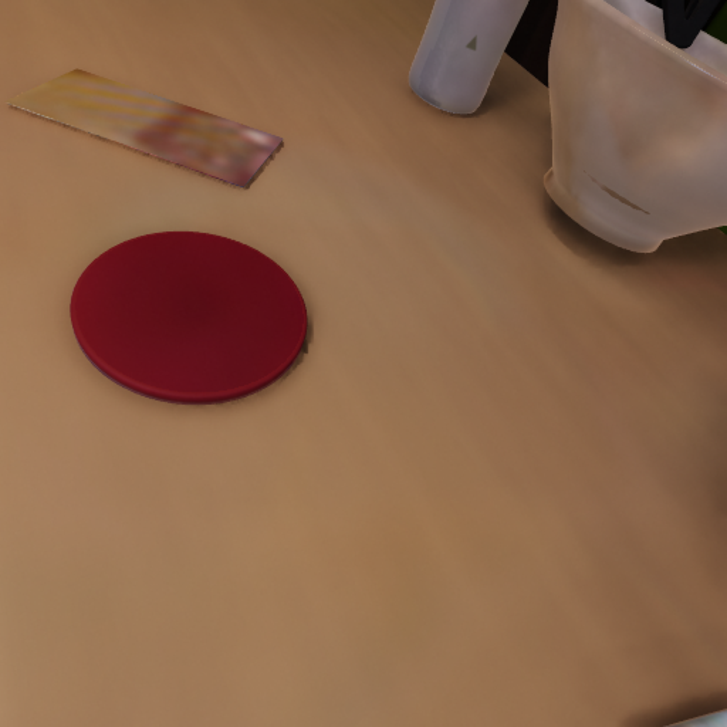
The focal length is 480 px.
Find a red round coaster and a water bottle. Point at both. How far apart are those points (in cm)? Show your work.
Red round coaster: pixel (162, 291), depth: about 19.3 cm
Water bottle: pixel (455, 84), depth: about 38.0 cm
Offset in the image plane: about 24.4 cm
Depth offset = 38.0 - 19.3 = 18.7 cm
Distance = sqrt(offset in the image plane^2 + depth offset^2) = sqrt(24.4^2 + 18.7^2) = 30.7 cm
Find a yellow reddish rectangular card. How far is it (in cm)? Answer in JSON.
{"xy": [202, 138], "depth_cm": 27.0}
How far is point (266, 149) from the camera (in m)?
0.282
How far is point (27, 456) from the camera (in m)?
0.147
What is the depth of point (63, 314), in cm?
18.0
